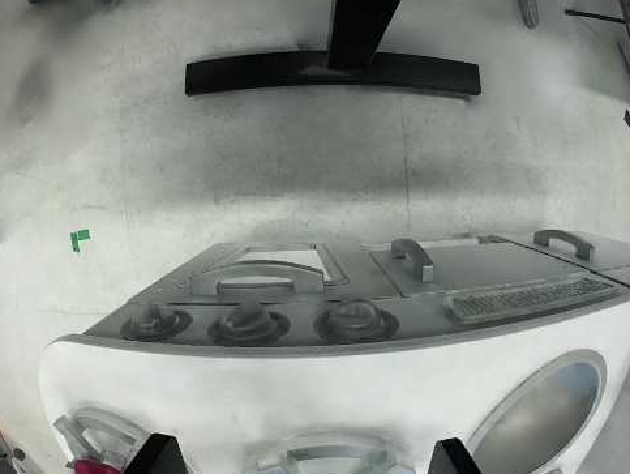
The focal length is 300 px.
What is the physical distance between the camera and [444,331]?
0.18 m

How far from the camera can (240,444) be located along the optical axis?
0.17 metres

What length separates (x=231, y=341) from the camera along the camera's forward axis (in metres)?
0.18

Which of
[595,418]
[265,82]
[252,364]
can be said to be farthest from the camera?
[265,82]

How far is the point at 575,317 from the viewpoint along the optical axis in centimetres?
15.3

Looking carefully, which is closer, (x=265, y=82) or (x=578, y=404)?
(x=578, y=404)

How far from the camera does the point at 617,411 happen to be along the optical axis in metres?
0.17

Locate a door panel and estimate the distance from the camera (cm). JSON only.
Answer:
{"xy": [322, 265], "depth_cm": 38.4}

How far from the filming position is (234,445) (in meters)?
0.17

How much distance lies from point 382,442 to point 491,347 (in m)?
0.09

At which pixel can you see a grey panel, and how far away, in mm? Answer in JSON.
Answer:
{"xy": [621, 256], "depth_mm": 273}

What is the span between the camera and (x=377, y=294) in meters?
0.25

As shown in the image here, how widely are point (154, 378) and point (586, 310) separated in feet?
1.01

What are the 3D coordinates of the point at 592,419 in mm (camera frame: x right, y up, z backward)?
(284, -186, -175)

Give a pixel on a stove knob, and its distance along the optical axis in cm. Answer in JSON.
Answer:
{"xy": [245, 319], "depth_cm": 19.6}

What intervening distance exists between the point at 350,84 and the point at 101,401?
1.947 ft

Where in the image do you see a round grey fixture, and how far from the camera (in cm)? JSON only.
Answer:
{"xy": [525, 413], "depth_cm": 22.8}

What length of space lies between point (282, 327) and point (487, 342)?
0.13m

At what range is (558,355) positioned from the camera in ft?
0.52

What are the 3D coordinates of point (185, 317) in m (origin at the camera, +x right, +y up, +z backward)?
(-0.100, -0.062, -0.215)

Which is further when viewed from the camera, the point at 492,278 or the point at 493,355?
the point at 492,278
